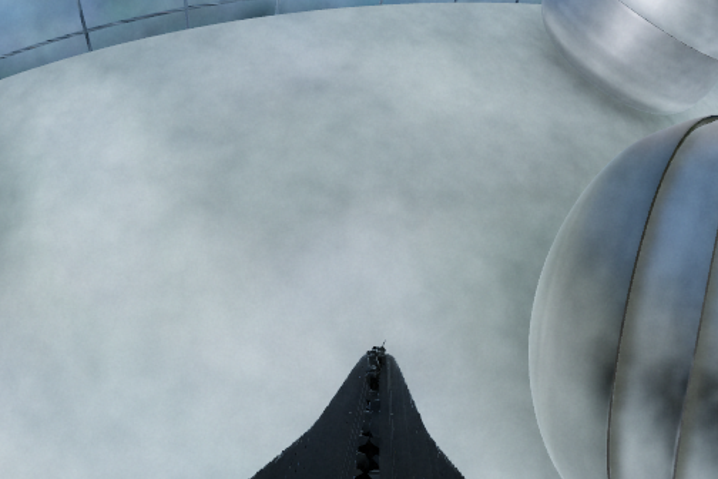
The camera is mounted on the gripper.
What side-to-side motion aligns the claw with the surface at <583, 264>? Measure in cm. right: 4.3 centimetres
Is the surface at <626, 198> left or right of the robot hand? right
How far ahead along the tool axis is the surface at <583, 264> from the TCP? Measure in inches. approximately 0.2 inches
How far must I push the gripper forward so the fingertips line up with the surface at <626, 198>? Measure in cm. approximately 1.0 centimetres
